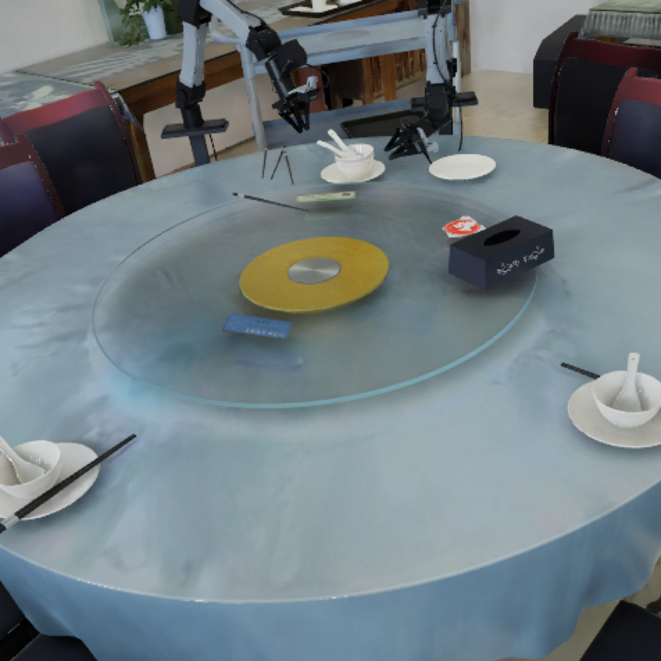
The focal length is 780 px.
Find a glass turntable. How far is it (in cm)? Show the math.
Position in the image: (243, 278)
Edge pixels: (89, 326), (452, 274)
Size in pixels = sqrt((452 - 89)**2 + (326 - 274)**2) = 367 px
Physical size ~ 77.1 cm
Distance = focal length * physical size / size in pixels = 780 * 77.1 / 367 = 163.9 cm
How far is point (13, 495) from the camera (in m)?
1.230
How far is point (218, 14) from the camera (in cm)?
218.0
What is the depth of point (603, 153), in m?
2.400
